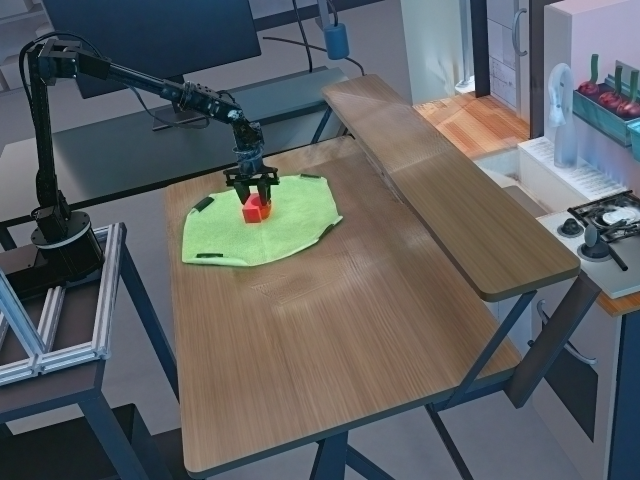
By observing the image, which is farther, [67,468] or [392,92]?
[392,92]

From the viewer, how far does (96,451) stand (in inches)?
43.79

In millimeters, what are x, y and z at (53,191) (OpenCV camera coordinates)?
(-428, -78, 1019)

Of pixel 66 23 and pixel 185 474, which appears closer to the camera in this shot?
pixel 185 474

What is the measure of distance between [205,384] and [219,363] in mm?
40

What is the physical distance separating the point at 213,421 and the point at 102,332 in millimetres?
251

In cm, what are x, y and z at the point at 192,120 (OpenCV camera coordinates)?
(-39.1, -36.6, 193.7)

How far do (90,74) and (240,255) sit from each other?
37.5 centimetres

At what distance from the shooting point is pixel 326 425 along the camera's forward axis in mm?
754

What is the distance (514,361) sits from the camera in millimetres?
780

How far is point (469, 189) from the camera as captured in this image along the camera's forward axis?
2.934 ft

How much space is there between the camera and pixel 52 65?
0.89 metres

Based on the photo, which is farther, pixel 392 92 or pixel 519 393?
pixel 392 92

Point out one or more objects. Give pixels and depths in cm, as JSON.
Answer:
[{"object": "green cloth", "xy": [286, 227], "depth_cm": 114.7}]

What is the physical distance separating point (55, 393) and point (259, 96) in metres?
1.25

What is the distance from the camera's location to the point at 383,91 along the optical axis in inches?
49.93

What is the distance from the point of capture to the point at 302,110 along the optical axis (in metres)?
1.80

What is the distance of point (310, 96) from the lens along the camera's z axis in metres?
1.85
